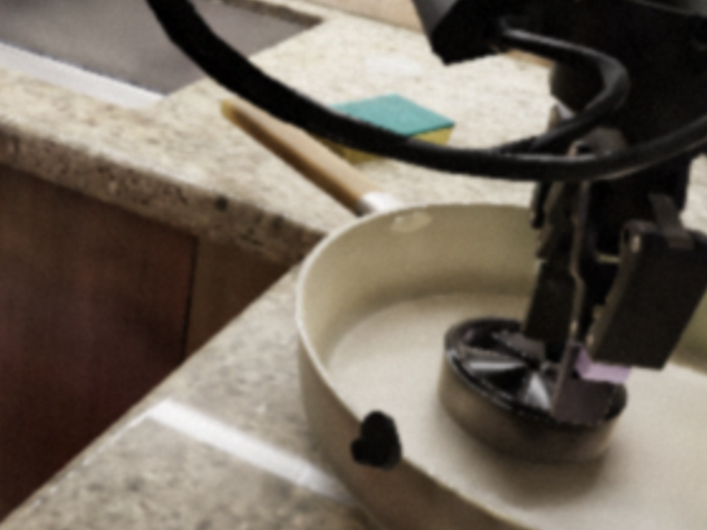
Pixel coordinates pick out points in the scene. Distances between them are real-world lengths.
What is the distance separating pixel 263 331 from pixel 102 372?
32.5 cm

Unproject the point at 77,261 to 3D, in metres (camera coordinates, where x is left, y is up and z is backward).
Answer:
(0.217, 0.003, -0.777)

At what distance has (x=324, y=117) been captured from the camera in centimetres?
20.3

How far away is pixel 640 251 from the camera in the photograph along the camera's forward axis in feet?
1.137

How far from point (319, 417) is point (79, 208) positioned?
396mm

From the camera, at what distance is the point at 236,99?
685 millimetres

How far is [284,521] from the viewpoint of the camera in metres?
0.417

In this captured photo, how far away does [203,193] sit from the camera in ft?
2.206

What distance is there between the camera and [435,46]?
30.1 centimetres

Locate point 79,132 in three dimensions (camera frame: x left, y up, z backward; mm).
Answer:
(199, 96, -715)

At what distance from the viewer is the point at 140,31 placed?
120.1 cm

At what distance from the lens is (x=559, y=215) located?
1.420 feet

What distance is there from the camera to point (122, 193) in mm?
694

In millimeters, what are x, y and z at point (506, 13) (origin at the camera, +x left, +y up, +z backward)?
(-45, 74, -297)

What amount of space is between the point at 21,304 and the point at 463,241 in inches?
16.12

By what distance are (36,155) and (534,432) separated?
1.396 ft
